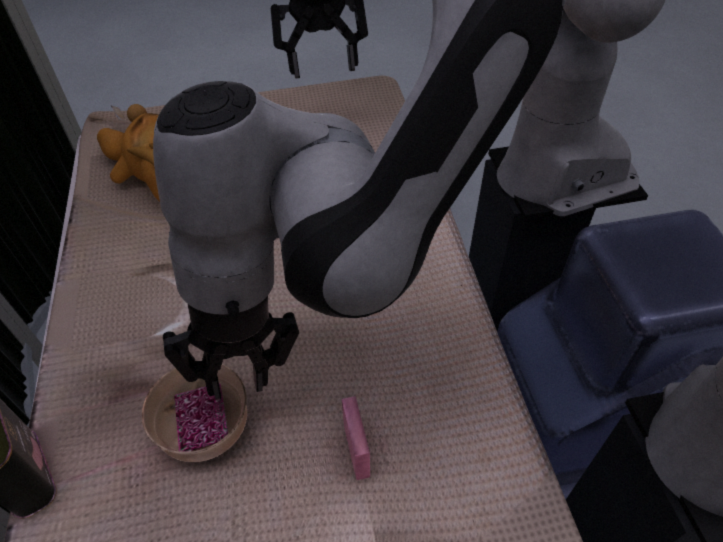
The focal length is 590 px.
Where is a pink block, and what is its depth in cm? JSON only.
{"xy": [360, 455], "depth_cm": 61.6}
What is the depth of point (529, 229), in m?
0.96
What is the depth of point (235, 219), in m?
0.44
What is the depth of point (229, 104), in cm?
40.6
